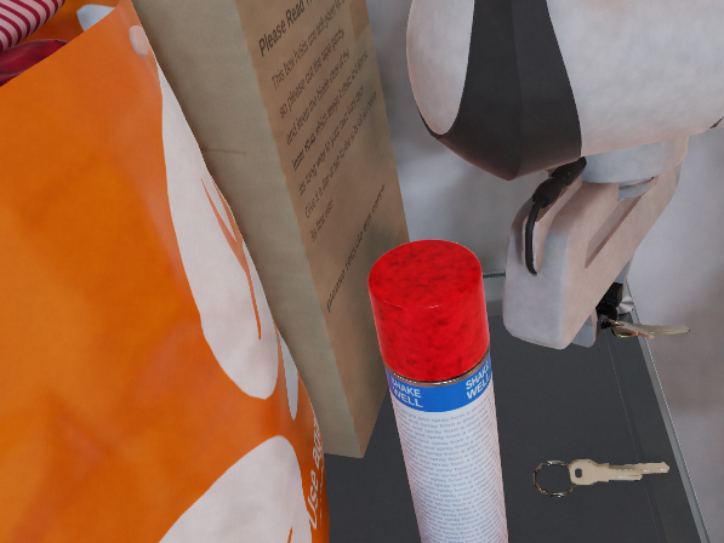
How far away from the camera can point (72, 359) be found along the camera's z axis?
0.230 metres

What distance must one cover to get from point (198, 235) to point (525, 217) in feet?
0.604

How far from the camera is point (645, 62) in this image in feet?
0.927

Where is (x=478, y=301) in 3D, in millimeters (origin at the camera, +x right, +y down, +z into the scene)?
(50, 13, 342)

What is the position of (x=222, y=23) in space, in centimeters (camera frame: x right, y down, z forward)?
(-6.1, -10.9, 35.5)

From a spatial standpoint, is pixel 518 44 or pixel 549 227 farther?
pixel 549 227

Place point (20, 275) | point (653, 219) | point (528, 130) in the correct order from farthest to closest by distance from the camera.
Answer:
point (653, 219) > point (528, 130) > point (20, 275)

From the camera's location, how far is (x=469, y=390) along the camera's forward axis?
1.187ft

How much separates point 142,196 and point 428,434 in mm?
187

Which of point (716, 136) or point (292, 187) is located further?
point (716, 136)

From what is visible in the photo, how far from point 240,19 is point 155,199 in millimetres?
124

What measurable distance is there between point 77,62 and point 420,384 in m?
0.197

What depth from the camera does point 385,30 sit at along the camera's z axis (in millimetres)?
575

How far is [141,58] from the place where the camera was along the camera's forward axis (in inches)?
10.63

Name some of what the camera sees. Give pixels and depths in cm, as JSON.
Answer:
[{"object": "keys", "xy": [613, 324], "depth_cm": 50.1}]

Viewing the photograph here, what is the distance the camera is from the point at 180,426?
0.284 meters

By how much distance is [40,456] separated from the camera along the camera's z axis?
21.9 centimetres

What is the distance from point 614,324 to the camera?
50.1 cm
